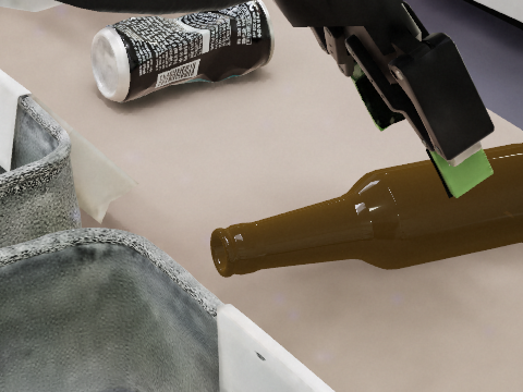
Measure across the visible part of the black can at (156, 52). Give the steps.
Actual size ≈ 12.2 cm
Opposite edges: (91, 67), (273, 28)
Apparent size = √((273 − 91)² + (67 − 28)²) = 186 px
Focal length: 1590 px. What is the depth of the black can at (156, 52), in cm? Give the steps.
Distance = focal length × actual size / apparent size = 1590 × 12.2 / 186 = 104.3 cm
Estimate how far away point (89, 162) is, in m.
0.837
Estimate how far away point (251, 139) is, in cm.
98.0
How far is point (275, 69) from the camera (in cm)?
107.0
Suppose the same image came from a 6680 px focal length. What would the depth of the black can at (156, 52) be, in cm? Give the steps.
Distance = focal length × actual size / apparent size = 6680 × 12.2 / 186 = 438.2 cm
